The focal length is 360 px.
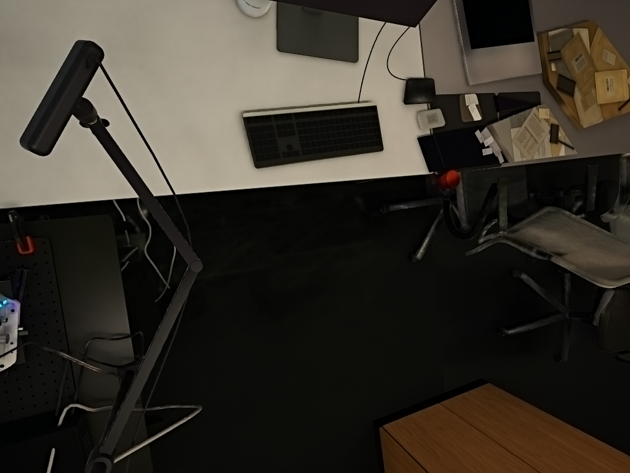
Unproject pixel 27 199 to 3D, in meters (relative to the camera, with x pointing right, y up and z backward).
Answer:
(-0.723, 0.092, -0.908)

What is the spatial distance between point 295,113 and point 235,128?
189mm

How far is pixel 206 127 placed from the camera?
1053 millimetres

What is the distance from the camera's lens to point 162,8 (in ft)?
3.28

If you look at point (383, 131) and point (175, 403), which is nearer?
point (383, 131)

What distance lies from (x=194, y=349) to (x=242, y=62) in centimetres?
142.4

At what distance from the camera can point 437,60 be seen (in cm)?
133.4

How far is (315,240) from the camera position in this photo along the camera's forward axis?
2092 millimetres

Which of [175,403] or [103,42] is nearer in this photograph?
[103,42]

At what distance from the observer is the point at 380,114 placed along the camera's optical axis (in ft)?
4.13

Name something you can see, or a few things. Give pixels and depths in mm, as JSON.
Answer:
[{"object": "black box", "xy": [425, 90], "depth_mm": 1294}, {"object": "black folder", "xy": [458, 156], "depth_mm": 1364}, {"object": "keyboard", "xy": [291, 136], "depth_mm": 1127}]

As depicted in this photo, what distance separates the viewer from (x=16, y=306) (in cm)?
85.6

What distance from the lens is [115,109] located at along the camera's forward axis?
969mm

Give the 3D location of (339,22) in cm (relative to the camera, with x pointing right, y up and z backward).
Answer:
(8.2, 69.9, -117.9)

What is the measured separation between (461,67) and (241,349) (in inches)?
66.53

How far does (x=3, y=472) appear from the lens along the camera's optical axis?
2.701 feet

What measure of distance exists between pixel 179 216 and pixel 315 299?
88.4 cm

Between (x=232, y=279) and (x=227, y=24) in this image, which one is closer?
(x=227, y=24)
